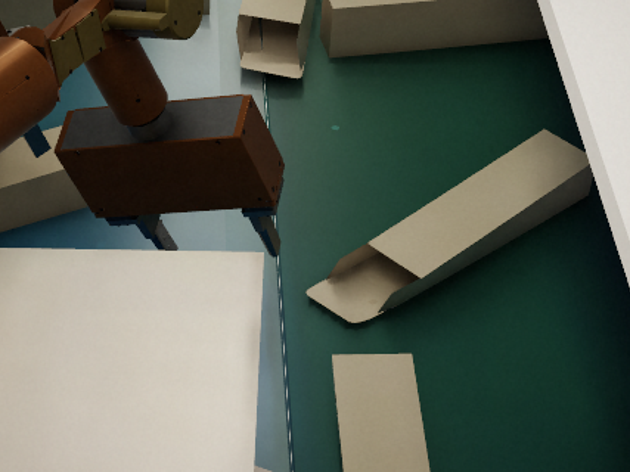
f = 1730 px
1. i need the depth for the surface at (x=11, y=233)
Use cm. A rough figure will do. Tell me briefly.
Approximately 160 centimeters.
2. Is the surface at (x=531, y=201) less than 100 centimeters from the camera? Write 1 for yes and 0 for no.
0
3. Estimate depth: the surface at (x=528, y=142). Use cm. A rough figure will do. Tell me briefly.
I'd say 168 centimeters.
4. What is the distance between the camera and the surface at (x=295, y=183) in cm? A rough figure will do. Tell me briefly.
Looks like 169 centimeters.
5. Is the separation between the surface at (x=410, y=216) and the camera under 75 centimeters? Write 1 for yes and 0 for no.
0
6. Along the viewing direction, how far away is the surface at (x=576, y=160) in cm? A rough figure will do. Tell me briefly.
Looks like 166 centimeters.
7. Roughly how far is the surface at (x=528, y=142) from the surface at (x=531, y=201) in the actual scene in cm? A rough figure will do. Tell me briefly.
approx 9 centimeters
